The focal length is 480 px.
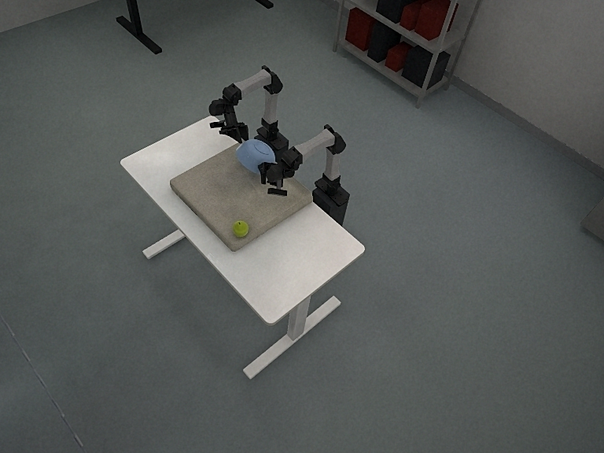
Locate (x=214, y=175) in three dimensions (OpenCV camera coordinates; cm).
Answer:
(-43.2, -25.0, 237.9)

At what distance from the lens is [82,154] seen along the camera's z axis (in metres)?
3.478

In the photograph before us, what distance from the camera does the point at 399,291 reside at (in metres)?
3.012

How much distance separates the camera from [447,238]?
3.290 metres

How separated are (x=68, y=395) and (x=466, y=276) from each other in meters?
2.416

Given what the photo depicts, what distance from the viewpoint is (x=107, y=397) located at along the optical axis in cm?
249.5

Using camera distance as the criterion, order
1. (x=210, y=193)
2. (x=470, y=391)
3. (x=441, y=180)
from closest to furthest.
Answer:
1. (x=210, y=193)
2. (x=470, y=391)
3. (x=441, y=180)

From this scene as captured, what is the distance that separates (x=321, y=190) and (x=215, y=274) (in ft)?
2.988

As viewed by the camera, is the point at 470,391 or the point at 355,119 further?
the point at 355,119

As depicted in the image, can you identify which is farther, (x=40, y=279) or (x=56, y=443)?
(x=40, y=279)

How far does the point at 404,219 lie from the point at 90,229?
2.088m

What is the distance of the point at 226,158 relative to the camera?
8.052 feet

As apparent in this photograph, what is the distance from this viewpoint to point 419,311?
9.640ft

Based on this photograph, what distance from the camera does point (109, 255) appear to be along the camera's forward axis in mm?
2996

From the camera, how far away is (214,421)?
2469 millimetres

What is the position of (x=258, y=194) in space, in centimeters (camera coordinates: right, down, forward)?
(-21.1, -15.4, 232.9)

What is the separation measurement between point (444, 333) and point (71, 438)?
208.0cm
